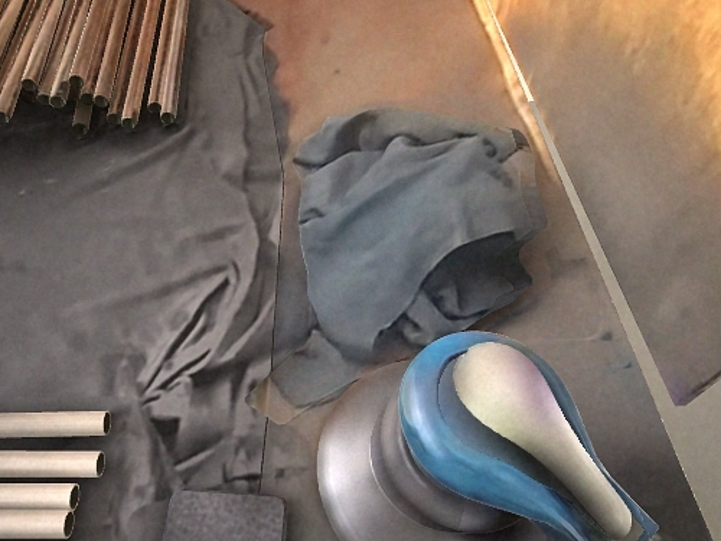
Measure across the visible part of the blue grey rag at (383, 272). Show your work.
Actual span ≈ 13.5 cm
Edge pixels: (304, 257), (516, 299)
Span in pixels = √((516 - 304)² + (299 - 257)²) = 216 px
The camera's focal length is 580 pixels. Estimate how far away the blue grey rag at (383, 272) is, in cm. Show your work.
Distance from the camera = focal length · actual span / span in pixels = 580 · 13.5 / 216 = 36.2 cm
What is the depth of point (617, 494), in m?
0.219
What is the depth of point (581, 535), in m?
0.217
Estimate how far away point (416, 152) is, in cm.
38.6
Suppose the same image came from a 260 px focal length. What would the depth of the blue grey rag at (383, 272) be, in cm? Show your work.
Distance from the camera = focal length · actual span / span in pixels = 260 · 13.5 / 216 = 16.2 cm
